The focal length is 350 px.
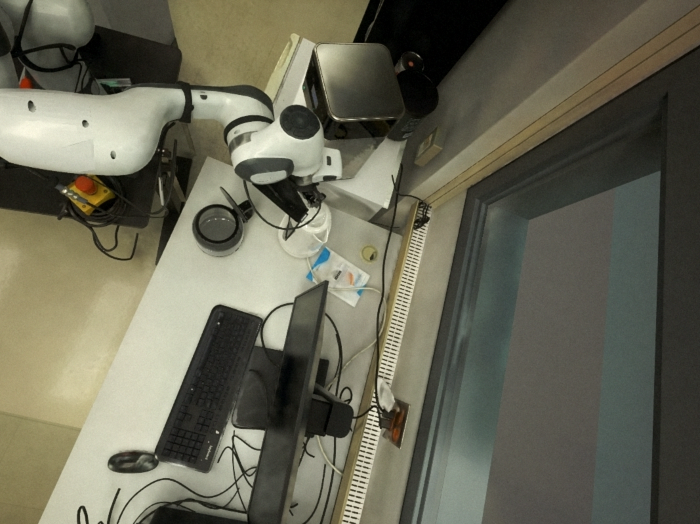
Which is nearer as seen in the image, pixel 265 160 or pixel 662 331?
pixel 662 331

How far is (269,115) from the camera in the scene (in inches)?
25.43

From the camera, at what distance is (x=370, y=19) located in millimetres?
2067

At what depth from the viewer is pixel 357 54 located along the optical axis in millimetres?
824

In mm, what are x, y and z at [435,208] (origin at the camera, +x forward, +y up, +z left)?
(1230, 189, -300)

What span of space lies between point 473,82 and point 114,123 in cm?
94.1

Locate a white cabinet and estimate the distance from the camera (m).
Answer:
(287, 57), 1.177 m

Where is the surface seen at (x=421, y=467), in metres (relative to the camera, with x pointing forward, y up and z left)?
(0.779, -0.463, -0.159)

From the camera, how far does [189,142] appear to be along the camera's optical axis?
132.2 centimetres

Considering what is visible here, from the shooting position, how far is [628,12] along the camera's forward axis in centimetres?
54.7

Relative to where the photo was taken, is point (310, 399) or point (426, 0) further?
point (426, 0)

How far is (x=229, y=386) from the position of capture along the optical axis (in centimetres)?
102.2

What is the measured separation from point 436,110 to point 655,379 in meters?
1.07

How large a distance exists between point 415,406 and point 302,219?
57.1 cm

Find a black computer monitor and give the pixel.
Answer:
(295, 418)

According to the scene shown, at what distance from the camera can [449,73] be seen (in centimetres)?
125.6

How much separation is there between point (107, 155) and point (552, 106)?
2.683 feet

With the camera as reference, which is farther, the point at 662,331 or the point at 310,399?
the point at 310,399

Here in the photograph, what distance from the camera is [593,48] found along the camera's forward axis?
1.975 feet

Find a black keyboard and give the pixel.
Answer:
[218,385]
